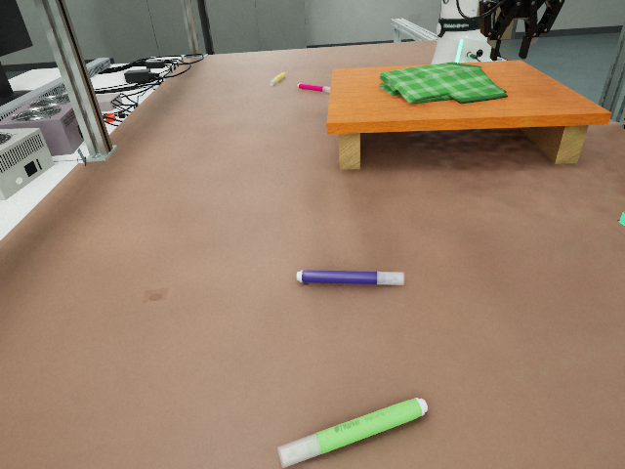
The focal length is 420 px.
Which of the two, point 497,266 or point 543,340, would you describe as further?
point 497,266

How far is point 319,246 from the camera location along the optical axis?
60.6 cm

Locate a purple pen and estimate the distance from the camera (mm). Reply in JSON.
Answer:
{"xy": [316, 274], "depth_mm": 529}

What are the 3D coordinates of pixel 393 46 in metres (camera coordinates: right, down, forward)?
(0.365, -0.852, 1.908)

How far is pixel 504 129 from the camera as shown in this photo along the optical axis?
0.96m

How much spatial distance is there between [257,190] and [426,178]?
12.22 inches

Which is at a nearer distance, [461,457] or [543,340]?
[461,457]

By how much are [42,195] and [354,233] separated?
620 millimetres

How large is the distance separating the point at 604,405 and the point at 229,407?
33.9 centimetres

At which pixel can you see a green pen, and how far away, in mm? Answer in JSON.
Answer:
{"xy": [338, 432], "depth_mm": 350}

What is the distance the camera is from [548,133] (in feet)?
2.66

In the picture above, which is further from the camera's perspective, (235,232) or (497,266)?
(235,232)

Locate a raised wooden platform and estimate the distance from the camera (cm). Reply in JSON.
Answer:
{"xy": [553, 131], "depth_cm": 79.1}

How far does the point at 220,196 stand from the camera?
0.75 m

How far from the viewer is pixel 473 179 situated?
759mm

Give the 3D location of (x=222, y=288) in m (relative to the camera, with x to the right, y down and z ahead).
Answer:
(-0.116, 0.069, 0.539)

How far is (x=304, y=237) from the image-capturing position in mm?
628

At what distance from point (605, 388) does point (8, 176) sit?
3.265 feet

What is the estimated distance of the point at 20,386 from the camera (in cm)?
42.6

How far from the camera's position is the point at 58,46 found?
82.4 centimetres
